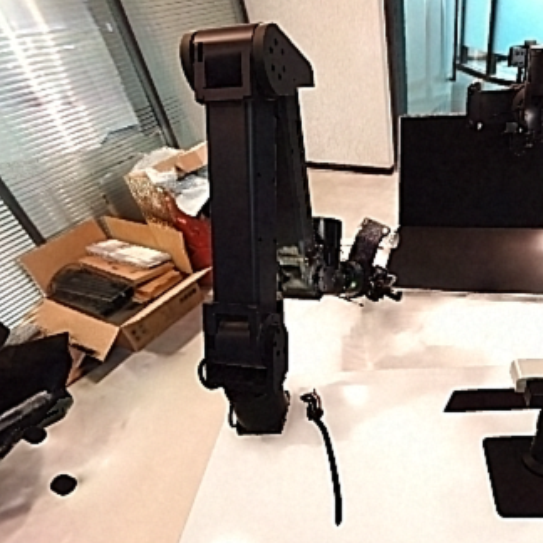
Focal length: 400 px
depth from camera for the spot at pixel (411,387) 44.8 cm, roughly.
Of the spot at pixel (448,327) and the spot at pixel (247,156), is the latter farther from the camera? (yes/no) No
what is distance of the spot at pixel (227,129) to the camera About 41.7 cm.
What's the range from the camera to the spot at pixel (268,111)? The camera is 43.5 cm from the spot at pixel (268,111).
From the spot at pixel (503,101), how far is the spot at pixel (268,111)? Close to 45.3 cm.
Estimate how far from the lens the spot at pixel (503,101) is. Its depth is about 63.8 cm.
